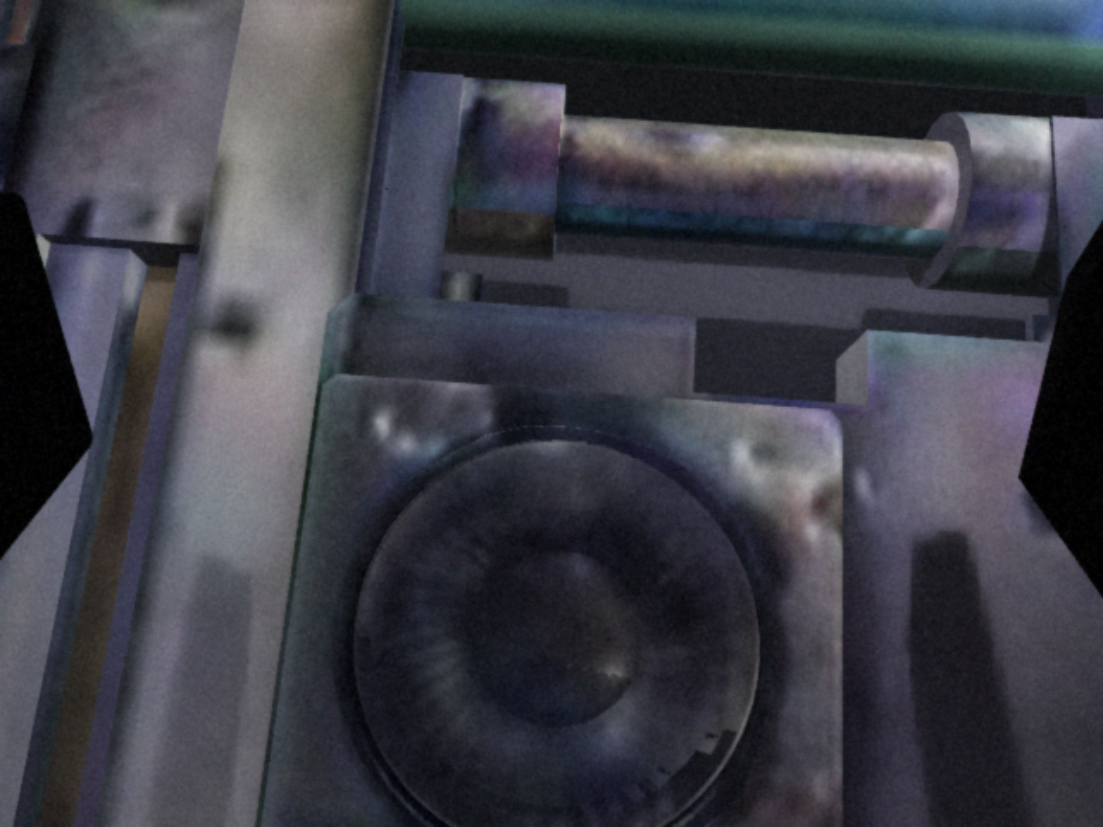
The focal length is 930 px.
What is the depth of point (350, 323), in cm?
12.4
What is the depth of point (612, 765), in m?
0.10
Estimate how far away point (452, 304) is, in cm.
12.5
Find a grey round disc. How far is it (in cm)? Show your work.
Location: (478, 614)
Edge pixels: (353, 634), (759, 634)
Apparent span = 759 - 353 = 406 px
Physical span ≈ 4.5 cm
Distance from the camera = focal length * physical span / apparent span = 930 * 4.5 / 406 = 10.3 cm
